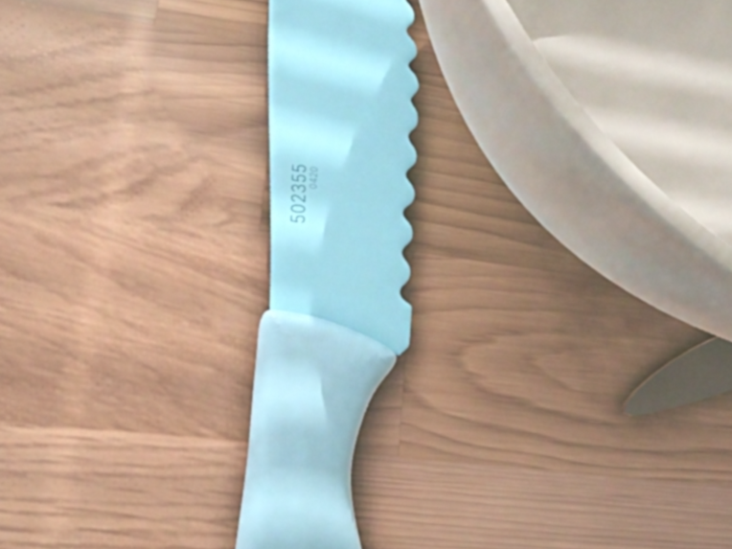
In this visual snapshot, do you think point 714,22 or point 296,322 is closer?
point 296,322

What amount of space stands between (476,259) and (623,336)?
0.145 feet

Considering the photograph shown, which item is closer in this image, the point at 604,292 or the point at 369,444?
the point at 369,444

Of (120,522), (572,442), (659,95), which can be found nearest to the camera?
(120,522)

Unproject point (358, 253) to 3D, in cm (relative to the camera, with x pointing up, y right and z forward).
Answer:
(0.5, -0.2, 16.3)

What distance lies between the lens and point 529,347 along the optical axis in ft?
0.57

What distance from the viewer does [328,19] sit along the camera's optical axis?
17.9cm

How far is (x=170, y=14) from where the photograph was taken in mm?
180

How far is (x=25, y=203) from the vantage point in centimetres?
16.0

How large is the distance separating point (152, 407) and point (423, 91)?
108 millimetres

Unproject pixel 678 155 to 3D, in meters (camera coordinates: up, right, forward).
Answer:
(0.033, 0.088, 0.191)

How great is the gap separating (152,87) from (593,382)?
0.442 feet

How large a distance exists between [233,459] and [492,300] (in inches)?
2.96

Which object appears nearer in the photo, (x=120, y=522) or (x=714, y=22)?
(x=120, y=522)

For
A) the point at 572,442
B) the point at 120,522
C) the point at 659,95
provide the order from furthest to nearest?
the point at 659,95
the point at 572,442
the point at 120,522

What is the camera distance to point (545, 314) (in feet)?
0.58

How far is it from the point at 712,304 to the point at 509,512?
8.1 cm

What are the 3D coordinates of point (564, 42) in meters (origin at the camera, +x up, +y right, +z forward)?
(0.065, 0.056, 0.194)

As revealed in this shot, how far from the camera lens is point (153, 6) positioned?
179mm

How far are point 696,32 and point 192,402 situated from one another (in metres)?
0.18

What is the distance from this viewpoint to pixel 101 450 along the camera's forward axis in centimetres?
14.8

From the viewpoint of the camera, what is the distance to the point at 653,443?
0.17m

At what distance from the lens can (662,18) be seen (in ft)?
0.67
